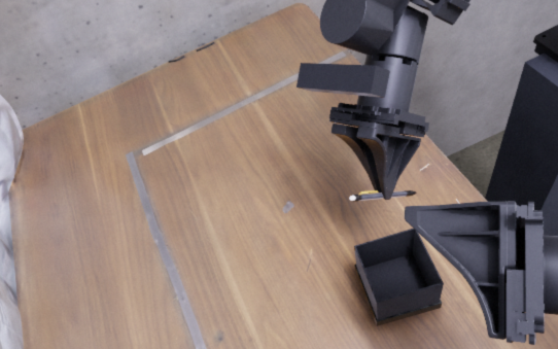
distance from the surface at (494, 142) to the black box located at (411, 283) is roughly 135.7 cm
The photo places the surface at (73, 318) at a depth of 72.6 cm.
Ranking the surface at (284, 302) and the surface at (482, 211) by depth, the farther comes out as the surface at (284, 302).
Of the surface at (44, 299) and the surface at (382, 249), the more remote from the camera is the surface at (44, 299).
